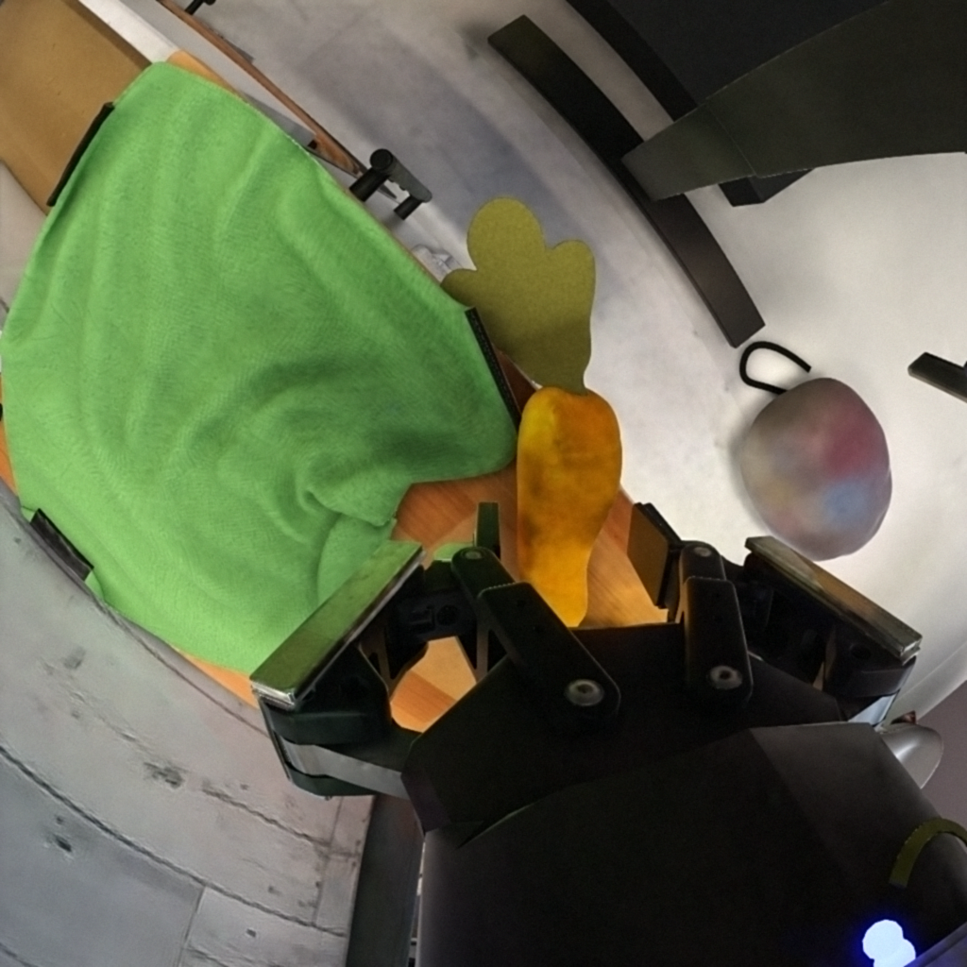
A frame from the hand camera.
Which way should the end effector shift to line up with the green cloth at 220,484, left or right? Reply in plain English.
To grasp the green cloth at 220,484, the jaws have to slide left.
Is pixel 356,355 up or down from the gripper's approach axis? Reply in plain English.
In the end effector's frame, the vertical direction toward pixel 356,355 is up.
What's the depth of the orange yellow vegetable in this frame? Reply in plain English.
The camera sees the orange yellow vegetable at a depth of 158 mm.
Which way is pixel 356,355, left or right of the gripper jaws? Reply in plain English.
The lateral correction needed for pixel 356,355 is to the left.
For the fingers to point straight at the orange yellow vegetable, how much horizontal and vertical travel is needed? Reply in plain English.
For the TCP to aim directly at the orange yellow vegetable, the required in-plane correction is 9 mm to the left and 67 mm up.
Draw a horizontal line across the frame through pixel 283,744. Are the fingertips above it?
Yes.
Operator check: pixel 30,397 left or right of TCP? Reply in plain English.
To line up with pixel 30,397, the gripper must shift left.
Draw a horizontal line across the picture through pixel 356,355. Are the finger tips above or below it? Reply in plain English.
The finger tips appear below pixel 356,355 in the picture.
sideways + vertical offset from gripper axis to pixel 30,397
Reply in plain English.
To center pixel 30,397 on the tool axis, the gripper moves 249 mm to the left and 57 mm up.
